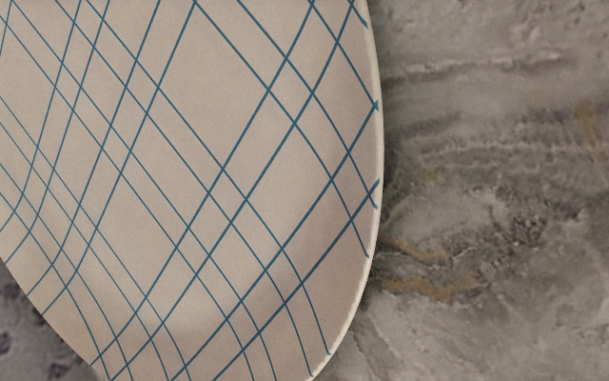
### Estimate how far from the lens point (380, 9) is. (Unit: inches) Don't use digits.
six inches

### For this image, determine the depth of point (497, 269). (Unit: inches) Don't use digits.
six inches

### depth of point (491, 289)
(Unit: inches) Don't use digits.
seven inches

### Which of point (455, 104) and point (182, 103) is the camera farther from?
point (182, 103)

